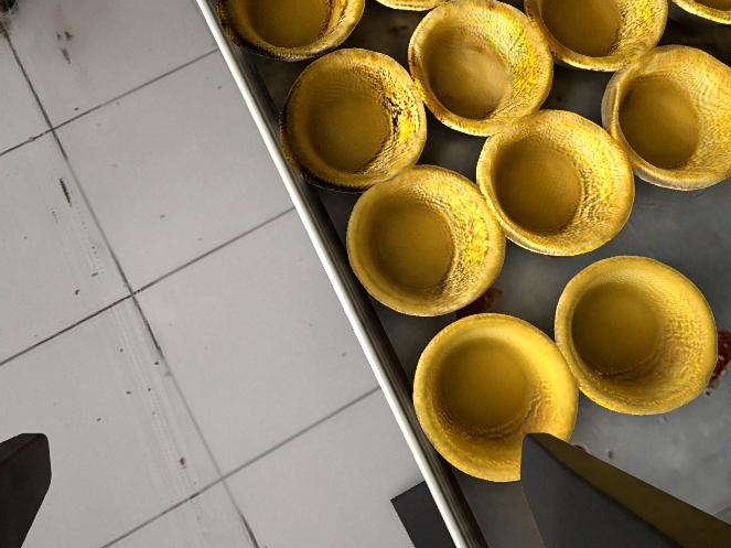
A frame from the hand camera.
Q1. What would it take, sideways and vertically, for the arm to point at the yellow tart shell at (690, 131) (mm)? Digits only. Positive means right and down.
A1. +180, -62

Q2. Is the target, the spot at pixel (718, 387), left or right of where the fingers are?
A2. right

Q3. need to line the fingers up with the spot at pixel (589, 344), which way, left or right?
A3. right

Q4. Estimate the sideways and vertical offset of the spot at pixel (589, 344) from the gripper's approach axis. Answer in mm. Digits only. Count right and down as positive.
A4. +125, +29

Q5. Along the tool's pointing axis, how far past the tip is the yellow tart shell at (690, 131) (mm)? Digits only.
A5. 157

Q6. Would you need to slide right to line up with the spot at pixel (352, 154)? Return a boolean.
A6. true

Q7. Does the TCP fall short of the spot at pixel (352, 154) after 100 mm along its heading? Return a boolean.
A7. true

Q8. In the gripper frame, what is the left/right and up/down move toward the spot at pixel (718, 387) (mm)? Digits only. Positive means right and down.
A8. +180, +47

